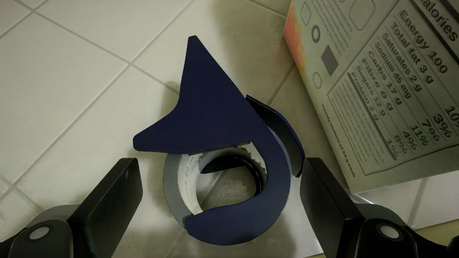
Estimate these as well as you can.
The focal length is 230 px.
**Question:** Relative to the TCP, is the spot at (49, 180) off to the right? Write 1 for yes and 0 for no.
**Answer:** 0

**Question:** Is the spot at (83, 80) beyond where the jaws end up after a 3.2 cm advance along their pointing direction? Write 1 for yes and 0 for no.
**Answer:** 1

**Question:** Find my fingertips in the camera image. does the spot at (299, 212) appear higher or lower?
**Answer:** lower

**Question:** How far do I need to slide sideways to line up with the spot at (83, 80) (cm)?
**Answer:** left: 10.5

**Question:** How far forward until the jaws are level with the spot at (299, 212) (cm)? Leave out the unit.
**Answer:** 1.0

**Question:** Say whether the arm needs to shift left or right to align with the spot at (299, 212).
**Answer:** right

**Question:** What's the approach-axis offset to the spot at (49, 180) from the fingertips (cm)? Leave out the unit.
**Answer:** 2.5

